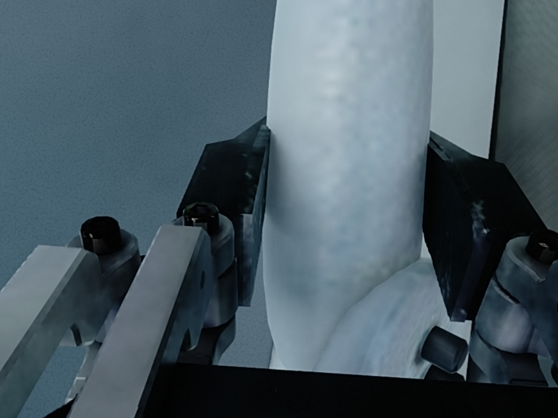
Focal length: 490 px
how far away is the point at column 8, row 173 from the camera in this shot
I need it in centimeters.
38.2 cm
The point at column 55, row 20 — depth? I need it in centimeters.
42.2 cm
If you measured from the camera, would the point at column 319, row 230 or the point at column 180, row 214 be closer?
the point at column 180, row 214
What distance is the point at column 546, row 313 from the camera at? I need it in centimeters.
6.4 cm
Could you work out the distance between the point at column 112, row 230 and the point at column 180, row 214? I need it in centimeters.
1.4 cm
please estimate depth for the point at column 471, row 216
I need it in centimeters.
8.3 cm
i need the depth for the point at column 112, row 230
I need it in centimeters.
6.8 cm
